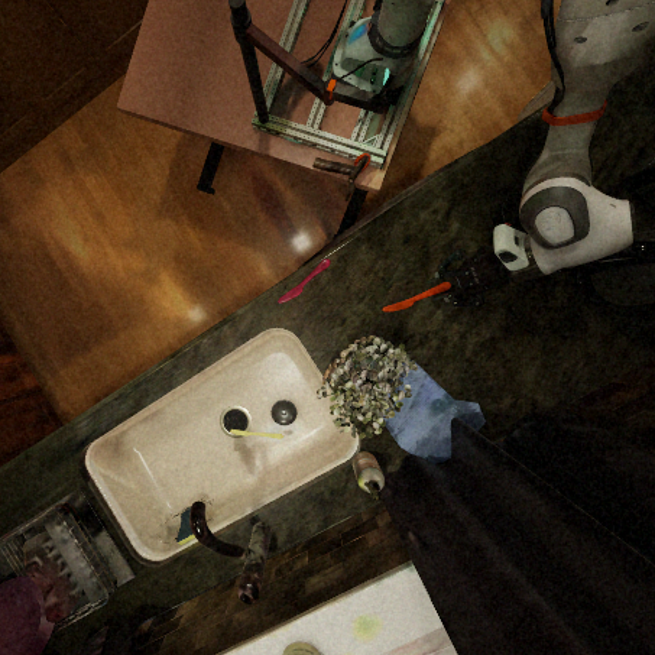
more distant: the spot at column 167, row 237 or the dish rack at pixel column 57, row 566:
The spot at column 167, row 237
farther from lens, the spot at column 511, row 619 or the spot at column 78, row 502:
The spot at column 78, row 502
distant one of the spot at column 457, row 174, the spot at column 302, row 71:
The spot at column 457, row 174
